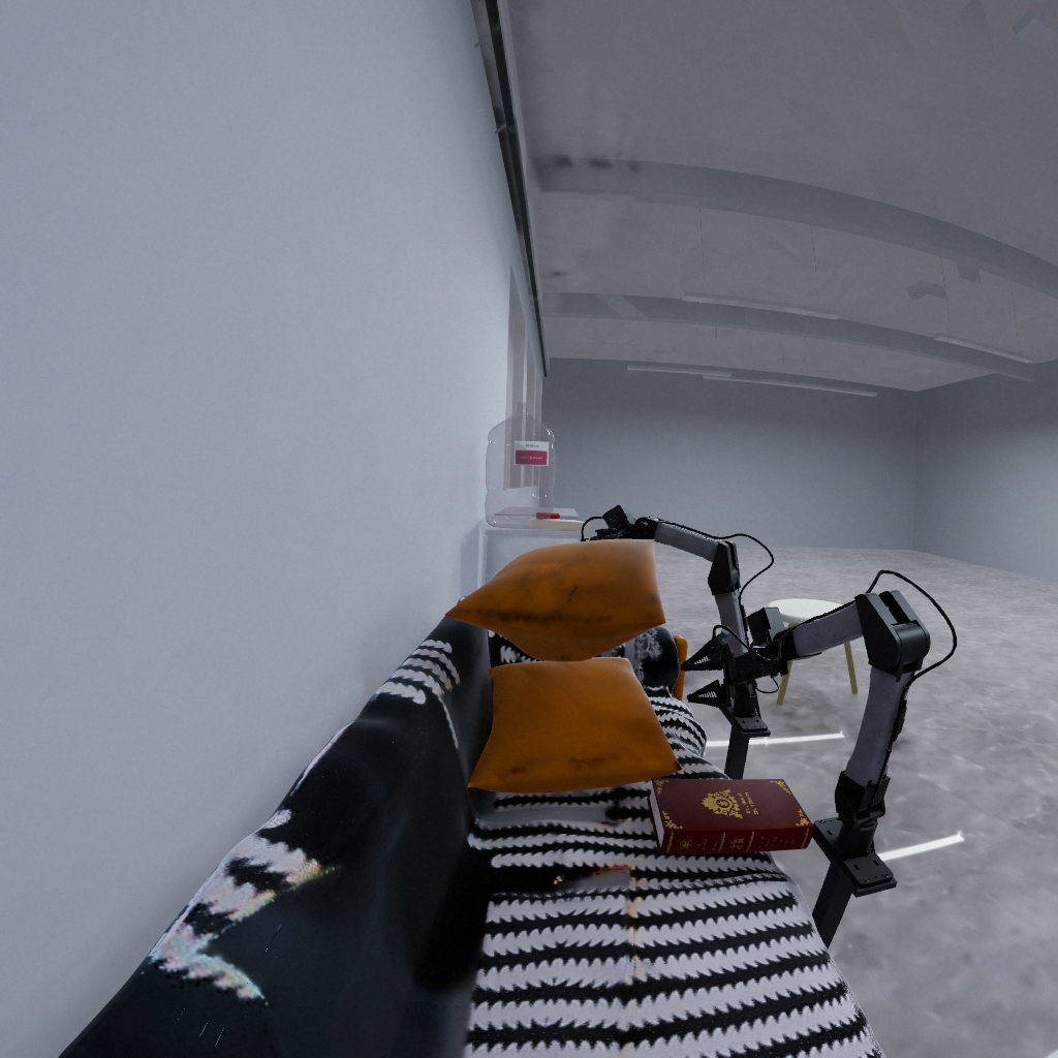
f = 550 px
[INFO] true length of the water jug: 0.50 meters
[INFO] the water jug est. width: 0.26 meters
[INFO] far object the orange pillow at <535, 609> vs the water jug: the water jug
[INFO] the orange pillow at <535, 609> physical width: 0.37 meters
